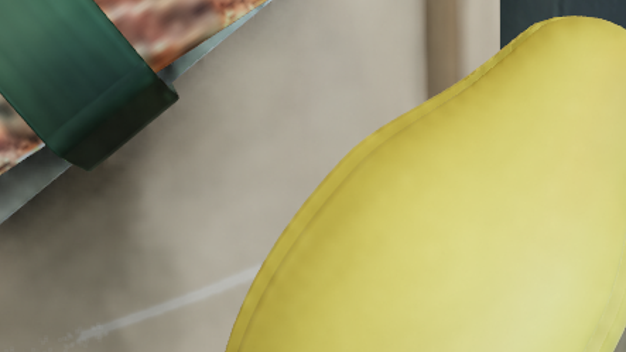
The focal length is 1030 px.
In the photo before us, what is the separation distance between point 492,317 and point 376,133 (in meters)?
0.023

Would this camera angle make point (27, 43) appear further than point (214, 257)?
No

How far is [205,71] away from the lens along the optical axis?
0.192 m

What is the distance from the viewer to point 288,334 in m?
0.096

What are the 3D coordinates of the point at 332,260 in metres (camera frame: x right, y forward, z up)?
(0.002, 0.095, -0.008)

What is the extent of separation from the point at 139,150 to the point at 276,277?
0.098 metres

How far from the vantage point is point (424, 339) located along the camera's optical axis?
0.294ft

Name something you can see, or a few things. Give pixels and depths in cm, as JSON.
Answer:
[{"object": "yellow banana", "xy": [533, 195], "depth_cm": 9.1}, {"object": "sushi", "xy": [65, 71], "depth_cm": 15.2}]

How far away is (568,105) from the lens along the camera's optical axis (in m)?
0.095

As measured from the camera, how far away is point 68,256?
19.3 centimetres

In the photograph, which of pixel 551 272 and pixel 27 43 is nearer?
pixel 551 272

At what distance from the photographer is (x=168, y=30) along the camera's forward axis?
0.155 meters

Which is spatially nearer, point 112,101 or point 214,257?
point 112,101

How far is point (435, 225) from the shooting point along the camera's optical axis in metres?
0.091

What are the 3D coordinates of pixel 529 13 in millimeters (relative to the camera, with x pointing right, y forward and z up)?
(42, 204, 32)

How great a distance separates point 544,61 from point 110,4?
7.8 centimetres

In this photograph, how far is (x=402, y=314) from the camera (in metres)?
0.090

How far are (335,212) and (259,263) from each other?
10.5cm
